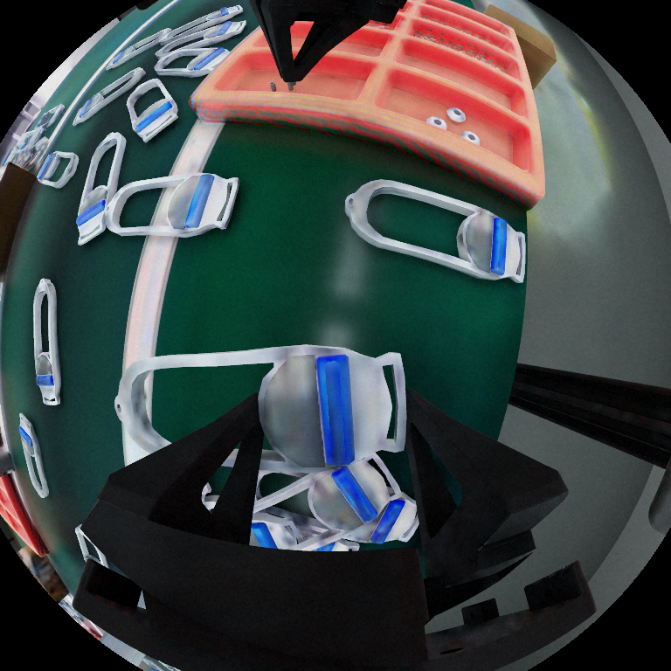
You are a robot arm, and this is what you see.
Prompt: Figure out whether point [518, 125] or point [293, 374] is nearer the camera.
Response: point [293, 374]

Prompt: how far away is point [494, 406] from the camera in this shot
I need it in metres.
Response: 0.186 m

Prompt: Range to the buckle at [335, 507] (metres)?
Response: 0.161 m

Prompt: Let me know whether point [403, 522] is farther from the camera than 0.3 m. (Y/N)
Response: N

